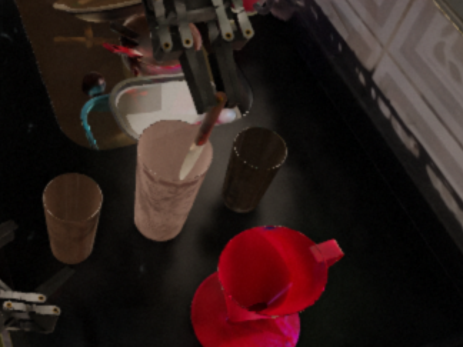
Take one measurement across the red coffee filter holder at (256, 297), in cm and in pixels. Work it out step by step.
Real span ≈ 8.9 cm
Edges: (217, 269), (298, 312)
Span in the image = √((298 - 217)² + (312 - 269)²) = 92 px
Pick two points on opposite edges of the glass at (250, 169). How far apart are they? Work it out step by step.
Real span ≈ 5.8 cm
Edges: (228, 162), (274, 177)
Span in the image = √((274 - 228)² + (177 - 162)²) = 48 px
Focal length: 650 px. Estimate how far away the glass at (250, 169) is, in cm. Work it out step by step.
Distance from the camera = focal length · real span / span in the image = 650 · 5.8 / 48 = 78.5 cm
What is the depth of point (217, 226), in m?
0.84
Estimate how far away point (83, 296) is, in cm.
77.1
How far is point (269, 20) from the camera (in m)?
1.08
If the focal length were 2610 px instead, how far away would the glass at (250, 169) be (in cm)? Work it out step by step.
Distance from the camera = focal length · real span / span in the image = 2610 · 5.8 / 48 = 315.4 cm
